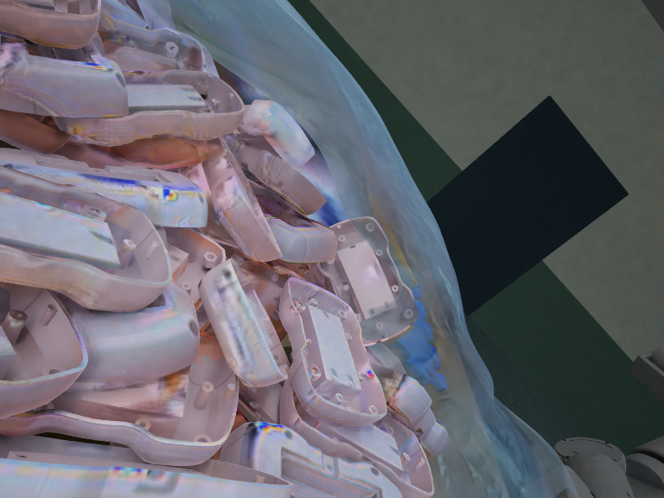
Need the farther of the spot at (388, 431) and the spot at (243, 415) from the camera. spot at (388, 431)
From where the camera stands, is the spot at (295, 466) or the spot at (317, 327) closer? spot at (295, 466)
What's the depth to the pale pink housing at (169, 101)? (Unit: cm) 23.1
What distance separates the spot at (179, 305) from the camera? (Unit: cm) 16.8
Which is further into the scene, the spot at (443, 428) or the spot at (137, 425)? spot at (443, 428)
